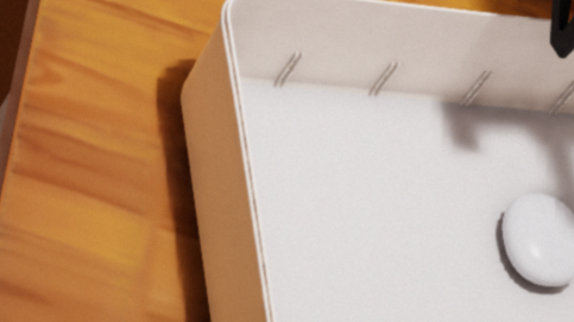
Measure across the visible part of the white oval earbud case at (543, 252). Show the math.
Actual span ≈ 5.5 cm
Edges: (543, 193), (543, 285)
Span in the image = 285 − 193 = 92 px
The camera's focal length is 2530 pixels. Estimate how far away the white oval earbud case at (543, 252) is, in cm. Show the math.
Distance from the camera = focal length × actual span / span in the image = 2530 × 5.5 / 92 = 151.2 cm
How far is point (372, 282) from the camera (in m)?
1.389
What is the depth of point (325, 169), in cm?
141.6
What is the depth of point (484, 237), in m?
1.437
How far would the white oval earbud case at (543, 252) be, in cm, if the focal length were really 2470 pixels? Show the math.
Distance from the camera = focal length × actual span / span in the image = 2470 × 5.5 / 92 = 147.7 cm
